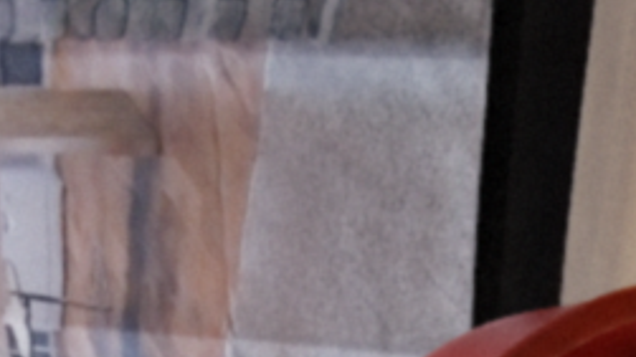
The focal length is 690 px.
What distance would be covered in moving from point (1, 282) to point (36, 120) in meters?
0.149

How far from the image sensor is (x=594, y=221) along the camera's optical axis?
46.2cm

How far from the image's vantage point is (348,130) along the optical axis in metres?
0.522

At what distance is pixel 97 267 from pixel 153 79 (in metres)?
0.166

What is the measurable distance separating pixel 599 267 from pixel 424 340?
0.152 metres

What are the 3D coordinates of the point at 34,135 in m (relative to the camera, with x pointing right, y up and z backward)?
(-0.231, 0.034, -0.566)

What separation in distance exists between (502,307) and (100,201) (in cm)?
35.5

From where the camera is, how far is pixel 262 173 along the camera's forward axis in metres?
0.540

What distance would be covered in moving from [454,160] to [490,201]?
93 mm

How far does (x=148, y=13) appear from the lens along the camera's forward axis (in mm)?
537

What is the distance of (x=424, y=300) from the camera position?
532mm

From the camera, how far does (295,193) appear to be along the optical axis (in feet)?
1.766

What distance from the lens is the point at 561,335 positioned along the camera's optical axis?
130 mm

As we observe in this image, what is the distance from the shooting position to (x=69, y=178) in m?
0.567

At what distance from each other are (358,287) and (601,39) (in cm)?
25.2

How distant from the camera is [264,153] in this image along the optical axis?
537mm

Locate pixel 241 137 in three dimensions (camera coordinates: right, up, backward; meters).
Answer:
(-0.059, 0.030, -0.538)

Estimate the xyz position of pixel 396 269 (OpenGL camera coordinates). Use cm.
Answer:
(6.1, -7.2, -53.4)
